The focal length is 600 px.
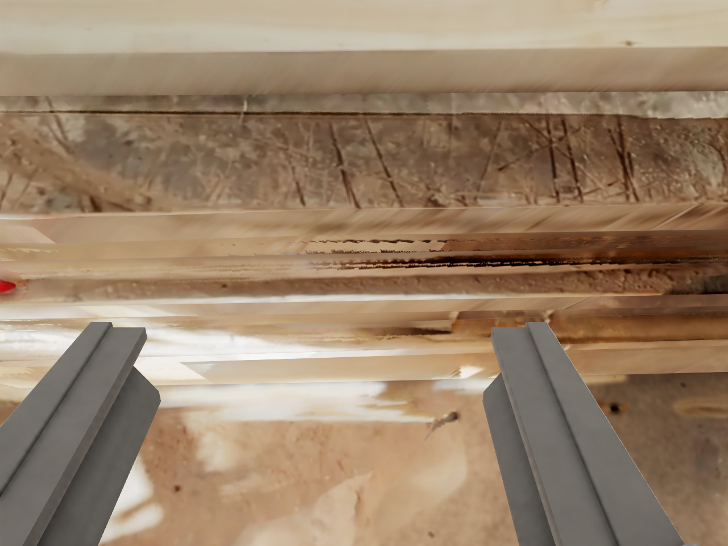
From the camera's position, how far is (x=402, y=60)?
389 millimetres

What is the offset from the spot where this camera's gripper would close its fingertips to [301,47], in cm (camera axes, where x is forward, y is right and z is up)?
(23.8, -3.0, 16.0)

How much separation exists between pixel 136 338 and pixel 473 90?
0.348m

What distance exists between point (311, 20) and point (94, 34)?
0.469ft

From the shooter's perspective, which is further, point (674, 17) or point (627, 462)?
point (674, 17)

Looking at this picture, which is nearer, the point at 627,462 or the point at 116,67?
the point at 627,462

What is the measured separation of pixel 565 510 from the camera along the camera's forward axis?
89 millimetres

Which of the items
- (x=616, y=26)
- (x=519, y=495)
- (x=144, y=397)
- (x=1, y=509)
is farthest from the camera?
(x=616, y=26)

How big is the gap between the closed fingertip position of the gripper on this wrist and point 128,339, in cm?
4.4

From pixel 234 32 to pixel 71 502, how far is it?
1.140ft

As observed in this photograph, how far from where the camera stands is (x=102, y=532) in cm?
10.9

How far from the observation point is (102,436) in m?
0.118

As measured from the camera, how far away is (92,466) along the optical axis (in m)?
0.112

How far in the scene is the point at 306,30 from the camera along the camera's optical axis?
15.26 inches

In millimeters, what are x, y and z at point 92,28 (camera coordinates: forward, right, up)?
(394, -179, 161)

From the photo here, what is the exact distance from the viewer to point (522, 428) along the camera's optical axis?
0.105 metres

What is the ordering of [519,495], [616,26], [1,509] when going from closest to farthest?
[1,509]
[519,495]
[616,26]

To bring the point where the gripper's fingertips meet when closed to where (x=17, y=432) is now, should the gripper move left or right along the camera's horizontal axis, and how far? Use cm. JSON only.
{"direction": "left", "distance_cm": 4.9}

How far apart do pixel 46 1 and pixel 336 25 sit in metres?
0.197

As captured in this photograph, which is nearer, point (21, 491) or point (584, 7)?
point (21, 491)

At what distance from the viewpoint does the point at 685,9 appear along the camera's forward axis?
382 millimetres

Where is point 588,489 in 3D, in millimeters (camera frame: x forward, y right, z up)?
(92, 34, -33)

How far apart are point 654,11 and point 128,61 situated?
34.2 cm

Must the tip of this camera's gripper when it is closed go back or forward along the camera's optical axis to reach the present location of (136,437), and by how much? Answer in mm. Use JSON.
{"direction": "back", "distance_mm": 20}

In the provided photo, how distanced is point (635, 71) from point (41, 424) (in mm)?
408

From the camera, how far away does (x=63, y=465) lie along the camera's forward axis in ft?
0.316

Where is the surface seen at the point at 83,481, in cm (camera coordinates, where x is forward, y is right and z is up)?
(10.9, -5.1, -3.8)
